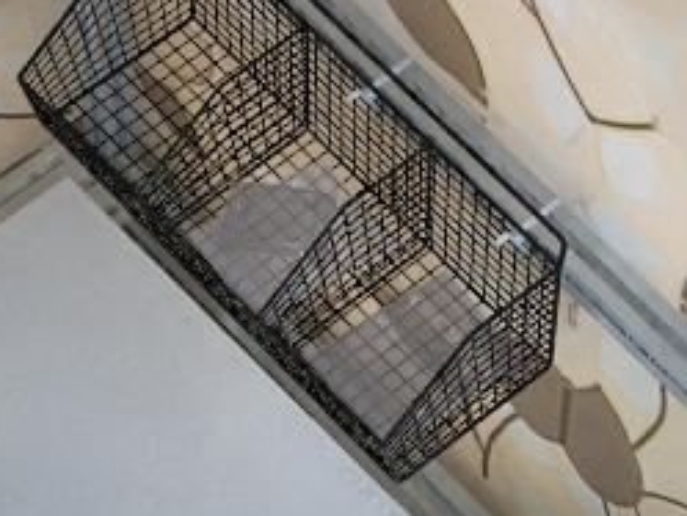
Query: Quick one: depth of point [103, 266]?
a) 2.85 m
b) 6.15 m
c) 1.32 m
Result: a
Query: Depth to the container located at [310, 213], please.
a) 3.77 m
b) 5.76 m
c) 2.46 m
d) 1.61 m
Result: c
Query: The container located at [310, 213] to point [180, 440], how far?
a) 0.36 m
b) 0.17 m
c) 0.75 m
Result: a
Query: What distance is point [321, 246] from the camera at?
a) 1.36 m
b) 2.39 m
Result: b
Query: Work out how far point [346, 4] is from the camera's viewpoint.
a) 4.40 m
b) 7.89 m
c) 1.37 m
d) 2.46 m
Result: d
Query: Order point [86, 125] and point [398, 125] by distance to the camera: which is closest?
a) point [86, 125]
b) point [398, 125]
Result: b
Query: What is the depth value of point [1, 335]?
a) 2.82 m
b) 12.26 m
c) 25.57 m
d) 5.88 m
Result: a
